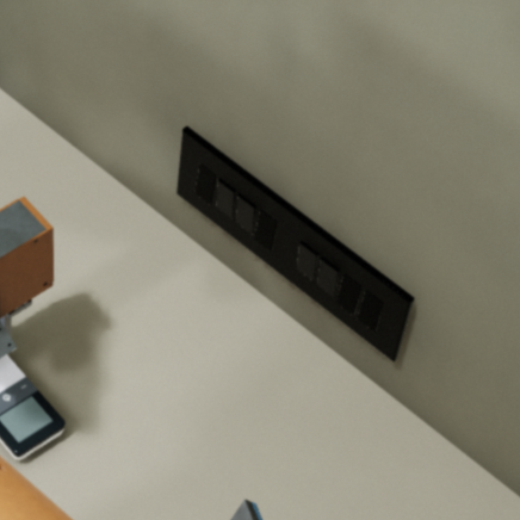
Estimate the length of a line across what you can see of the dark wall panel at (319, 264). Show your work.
Actual size ~ 26.7 cm
Edge pixels: (180, 156), (405, 331)
Apparent size = sqrt((405 - 180)**2 + (331 - 156)**2) = 285 px
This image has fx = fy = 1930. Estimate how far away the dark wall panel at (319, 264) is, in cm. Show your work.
Distance from the camera = focal length * actual size / apparent size = 1930 * 26.7 / 285 = 180.8 cm
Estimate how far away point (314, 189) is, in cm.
166.6
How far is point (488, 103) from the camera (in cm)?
142.6
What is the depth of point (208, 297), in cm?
183.6
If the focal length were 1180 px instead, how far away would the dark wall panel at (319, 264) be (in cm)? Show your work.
Distance from the camera = focal length * actual size / apparent size = 1180 * 26.7 / 285 = 110.5 cm
